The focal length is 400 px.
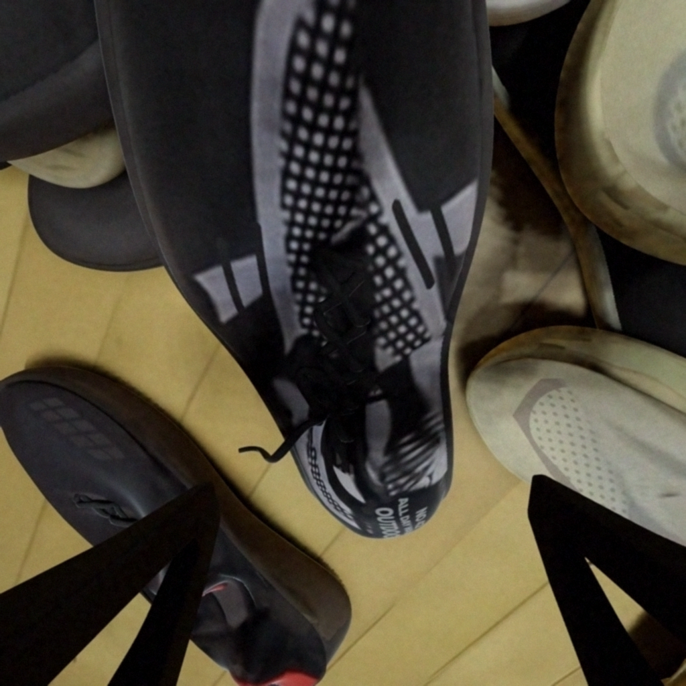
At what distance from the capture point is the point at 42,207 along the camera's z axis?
181mm

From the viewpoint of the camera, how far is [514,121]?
0.14m

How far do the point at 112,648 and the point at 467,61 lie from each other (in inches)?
18.57

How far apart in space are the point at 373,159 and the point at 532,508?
9.7 centimetres

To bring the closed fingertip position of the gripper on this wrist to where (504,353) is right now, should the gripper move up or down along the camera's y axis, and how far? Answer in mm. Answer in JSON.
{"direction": "up", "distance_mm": 38}

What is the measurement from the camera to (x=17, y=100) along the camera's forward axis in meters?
0.09

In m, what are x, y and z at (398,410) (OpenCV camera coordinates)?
(0.019, 0.023, 0.139)

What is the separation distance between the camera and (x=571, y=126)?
0.10 meters

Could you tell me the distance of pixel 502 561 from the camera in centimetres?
24.8

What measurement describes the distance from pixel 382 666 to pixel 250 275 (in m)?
0.32

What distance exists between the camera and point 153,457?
0.725ft

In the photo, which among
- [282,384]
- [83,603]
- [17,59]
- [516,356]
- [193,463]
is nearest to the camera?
[83,603]

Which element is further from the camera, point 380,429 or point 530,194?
point 530,194

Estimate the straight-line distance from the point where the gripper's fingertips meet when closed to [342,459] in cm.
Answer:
4.5

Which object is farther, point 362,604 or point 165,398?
point 362,604

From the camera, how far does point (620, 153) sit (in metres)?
0.10

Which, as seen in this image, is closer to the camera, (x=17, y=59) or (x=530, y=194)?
(x=17, y=59)

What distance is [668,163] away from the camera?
3.95 inches

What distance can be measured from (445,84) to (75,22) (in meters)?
0.08

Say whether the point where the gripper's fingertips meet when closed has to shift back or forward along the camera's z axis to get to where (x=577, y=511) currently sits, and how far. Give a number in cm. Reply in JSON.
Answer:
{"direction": "back", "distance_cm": 2.7}

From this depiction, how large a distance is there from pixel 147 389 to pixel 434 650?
0.881 feet

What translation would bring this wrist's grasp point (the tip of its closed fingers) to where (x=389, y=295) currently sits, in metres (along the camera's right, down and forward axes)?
(0.006, -0.056, 0.005)

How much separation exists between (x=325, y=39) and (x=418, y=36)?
1.9 cm

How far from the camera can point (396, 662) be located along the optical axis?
0.964 feet

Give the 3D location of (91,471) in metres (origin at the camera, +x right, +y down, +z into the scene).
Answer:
(-0.153, 0.079, 0.243)

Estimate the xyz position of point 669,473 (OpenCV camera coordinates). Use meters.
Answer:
(0.122, 0.049, 0.148)

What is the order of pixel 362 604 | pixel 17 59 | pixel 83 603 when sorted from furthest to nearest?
pixel 362 604
pixel 17 59
pixel 83 603
